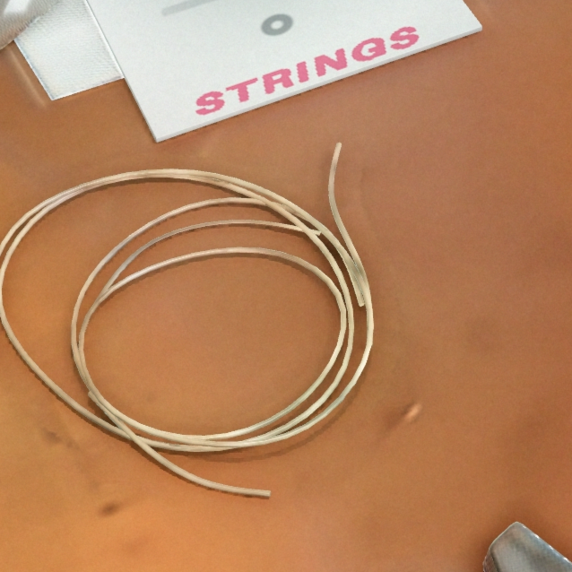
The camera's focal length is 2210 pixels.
the surface at column 448, row 19 range from camera	26 in
distance camera to the surface at column 195, row 20	26 in
distance between the surface at column 114, row 250 and the surface at column 342, row 11	4 in
the surface at column 411, row 23 depth estimate	26 in
the surface at column 114, row 250 observed depth	24 in
